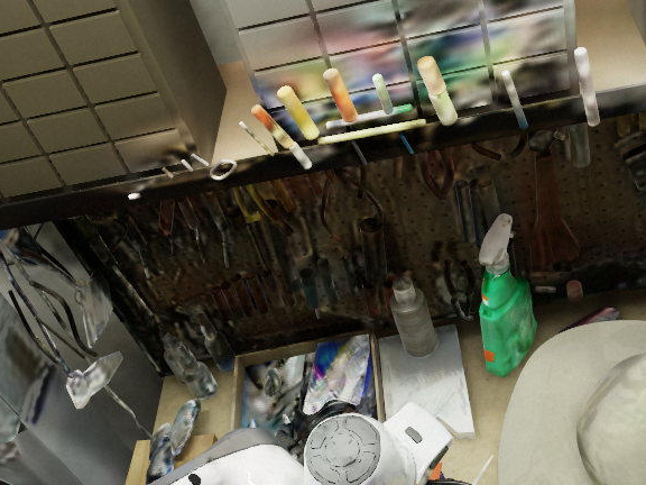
Prompt: Range to the silver packet located at [351, 371]? Answer in cm. Number only.
Response: 131

Prompt: Range to the green spray bottle located at [510, 337]? Answer in cm. Number only.
Response: 122

Prompt: Range to the point at [284, 220]? Answer in cm. Number only.
Response: 123

Prompt: Range to the grey bottle located at [417, 336]? Answer in cm. Number only.
Response: 127

Prompt: Range to the point at [266, 325]? Answer in cm. Number only.
Response: 140

